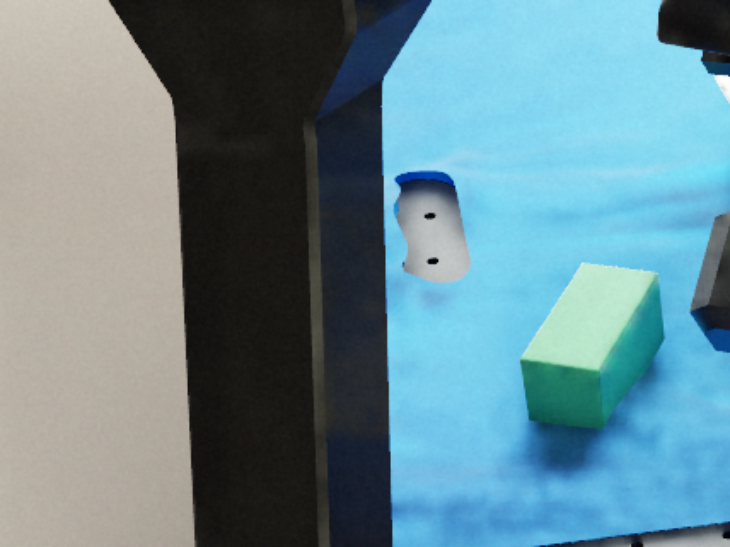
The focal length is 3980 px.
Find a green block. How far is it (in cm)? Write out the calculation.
Location: (604, 351)
Endpoints: (547, 317), (640, 378)
Size in the image = √((640 − 547)² + (378 − 317)²) = 111 px
Actual size ≈ 4.0 cm
Depth = focal length × actual size / size in the image = 3980 × 4.0 / 111 = 143.4 cm
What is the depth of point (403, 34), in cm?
94.0
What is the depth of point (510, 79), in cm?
152.6
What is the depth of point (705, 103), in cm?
149.6
